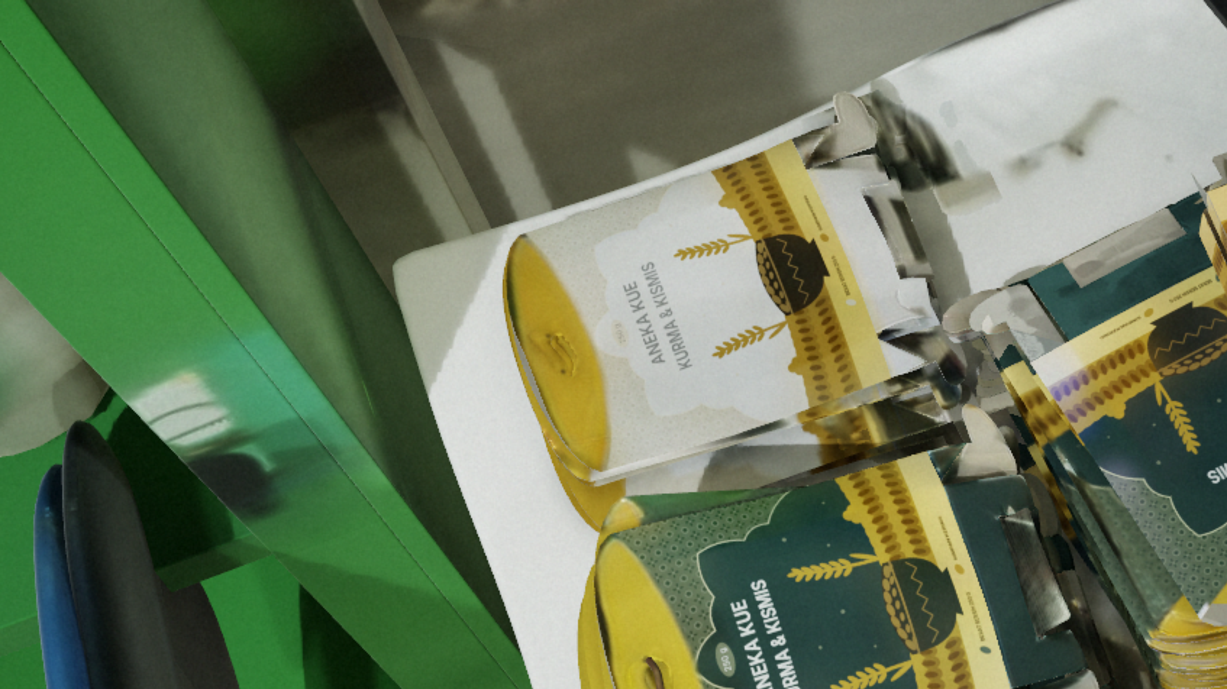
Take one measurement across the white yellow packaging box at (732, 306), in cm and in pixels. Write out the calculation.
True size ≈ 22.8 cm
Edge pixels: (531, 389), (916, 231)
Size in the image = √((916 - 531)² + (389 - 231)²) = 416 px
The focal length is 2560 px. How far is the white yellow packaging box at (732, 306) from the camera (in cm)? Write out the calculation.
Depth = focal length × true size / size in the image = 2560 × 22.8 / 416 = 140.3 cm
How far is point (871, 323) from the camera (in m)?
1.38
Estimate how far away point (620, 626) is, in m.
1.25
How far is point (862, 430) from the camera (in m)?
1.39
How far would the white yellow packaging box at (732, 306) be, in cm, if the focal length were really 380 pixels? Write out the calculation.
Depth = focal length × true size / size in the image = 380 × 22.8 / 416 = 20.8 cm
